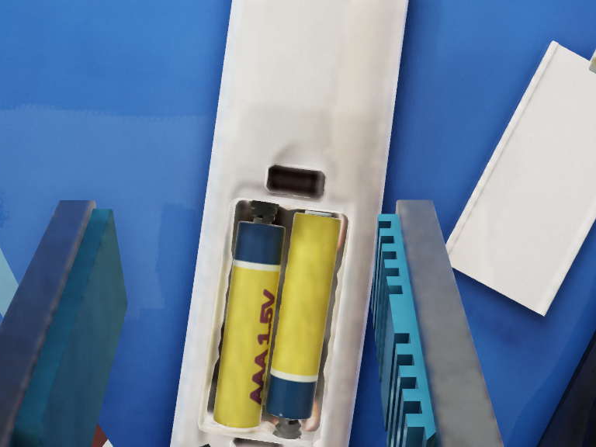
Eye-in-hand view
How far back from the lens is the white battery cover at column 576, row 148? roughly 181 millimeters
What's the camera's distance to the point at column 96, row 356? roughly 121 millimeters
How far off is the yellow battery at column 254, row 258 from whoever took this picture? roughly 168 millimeters
Estimate the camera's range to the point at column 351, row 385. roughly 170 millimeters
Where along the depth axis is the point at column 347, row 25, counting from the camera? roughly 167 millimeters
